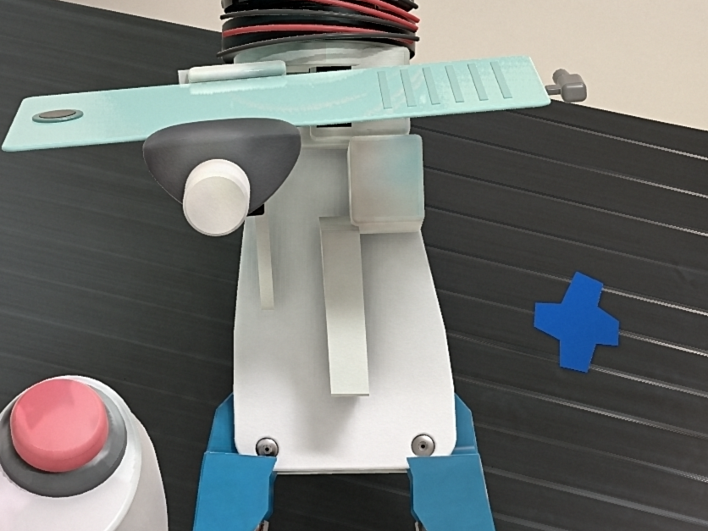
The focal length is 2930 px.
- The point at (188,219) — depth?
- About 0.757 metres
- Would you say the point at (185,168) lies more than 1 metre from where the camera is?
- No
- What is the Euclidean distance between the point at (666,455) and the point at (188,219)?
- About 0.260 metres
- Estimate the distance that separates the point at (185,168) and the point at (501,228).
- About 0.256 metres
